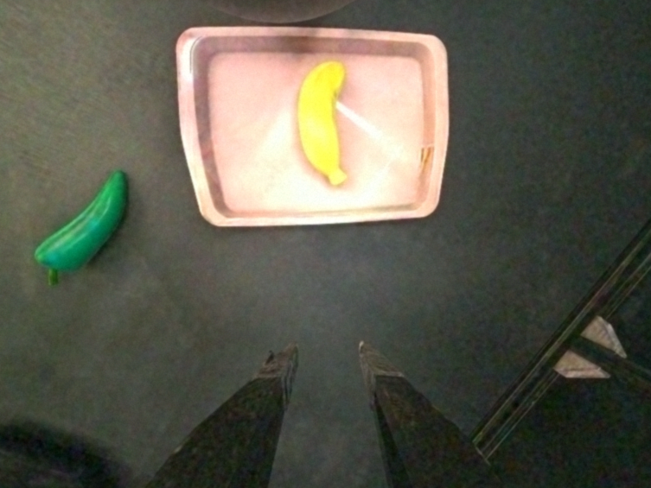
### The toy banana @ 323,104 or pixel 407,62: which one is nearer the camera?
Closer: the toy banana @ 323,104

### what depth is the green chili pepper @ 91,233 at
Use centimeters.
Roughly 17.4 cm.

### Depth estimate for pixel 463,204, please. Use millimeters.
I'd estimate 224 mm.

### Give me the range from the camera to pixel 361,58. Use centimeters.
18.8 cm from the camera.

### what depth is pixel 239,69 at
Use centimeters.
Around 18.1 cm.

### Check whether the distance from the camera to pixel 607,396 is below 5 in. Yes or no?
No.

